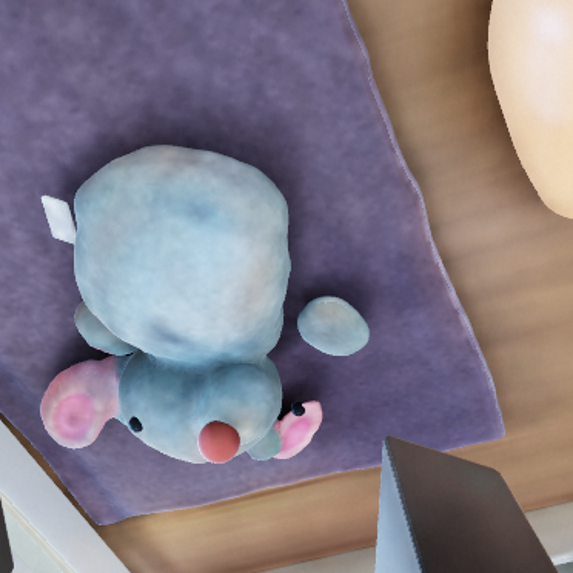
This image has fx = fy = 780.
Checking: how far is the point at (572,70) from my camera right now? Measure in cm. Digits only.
9.8
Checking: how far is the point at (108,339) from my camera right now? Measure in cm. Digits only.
14.7
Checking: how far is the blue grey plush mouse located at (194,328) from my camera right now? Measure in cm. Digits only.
12.8
